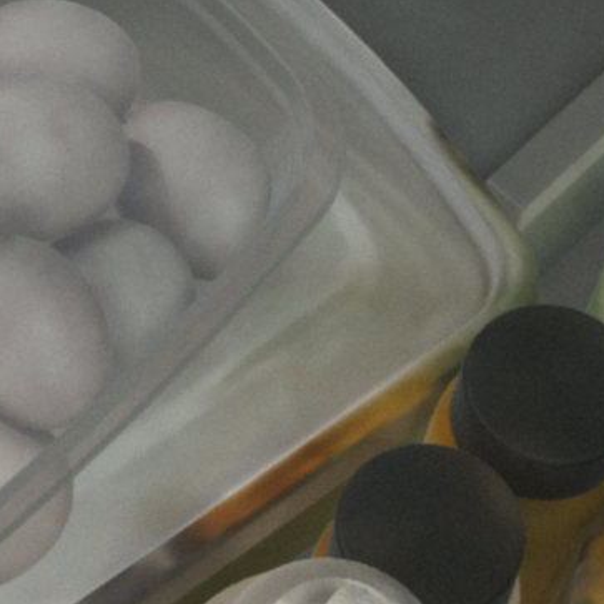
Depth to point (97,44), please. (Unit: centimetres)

99.9 cm.

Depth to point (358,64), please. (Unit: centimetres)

105.9 cm.

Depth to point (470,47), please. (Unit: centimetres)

109.3 cm.

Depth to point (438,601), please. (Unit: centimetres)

92.6 cm.

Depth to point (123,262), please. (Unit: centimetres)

96.5 cm.

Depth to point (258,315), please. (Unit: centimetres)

101.6 cm.

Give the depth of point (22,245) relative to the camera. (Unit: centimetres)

93.3 cm.

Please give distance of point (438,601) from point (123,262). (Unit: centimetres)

12.2 cm.

